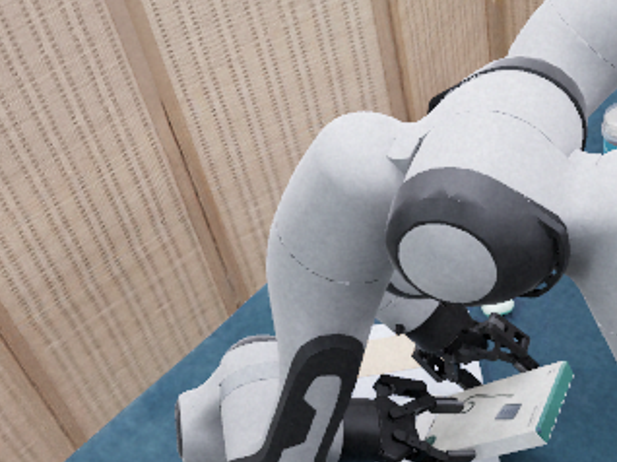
more remote of the point at column 406, row 169 and the point at column 53, row 373	The point at column 53, row 373
distance camera to the point at column 487, row 99	70 centimeters
the point at column 78, row 356 → the point at column 127, row 109 length	57 centimeters
point-to-point distance the point at column 80, row 61–the point at column 53, row 373	70 centimeters
distance the point at column 309, row 72 to the point at column 406, row 169	135 centimeters
nearer of the point at column 78, row 356 and the point at column 80, row 61	The point at column 80, row 61
the point at column 127, row 109 depth (from camera)	190 centimeters
